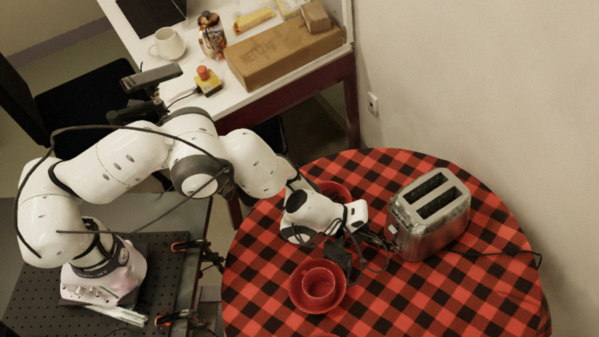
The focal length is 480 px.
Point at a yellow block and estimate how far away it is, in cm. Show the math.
Pixel: (262, 14)
Opposite edges: (232, 29), (270, 10)
Size in the image = √((270 - 232)² + (29 - 10)²) = 42 px
Actual size ≈ 19.0 cm
Depth = focal length × actual size / size in the image = 480 × 19.0 / 42 = 217.1 cm
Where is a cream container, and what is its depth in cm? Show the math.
Pixel: (168, 46)
Opposite edges: (164, 58), (169, 27)
Size in the image = √((169 - 164)² + (58 - 27)²) = 31 px
Actual size ≈ 12.8 cm
Depth = focal length × actual size / size in the image = 480 × 12.8 / 31 = 198.2 cm
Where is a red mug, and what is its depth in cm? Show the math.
Pixel: (322, 294)
Opposite edges: (317, 267), (319, 306)
Size in the image = √((319 - 317)² + (306 - 267)²) = 39 px
Actual size ≈ 10.9 cm
Depth = focal length × actual size / size in the image = 480 × 10.9 / 39 = 134.2 cm
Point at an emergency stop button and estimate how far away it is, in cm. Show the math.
Pixel: (205, 76)
Opposite edges: (204, 95), (211, 70)
Size in the image = √((211 - 204)² + (95 - 70)²) = 26 px
Actual size ≈ 10.1 cm
Depth = focal length × actual size / size in the image = 480 × 10.1 / 26 = 186.5 cm
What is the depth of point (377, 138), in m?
2.331
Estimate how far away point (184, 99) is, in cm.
185.7
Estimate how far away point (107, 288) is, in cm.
119.6
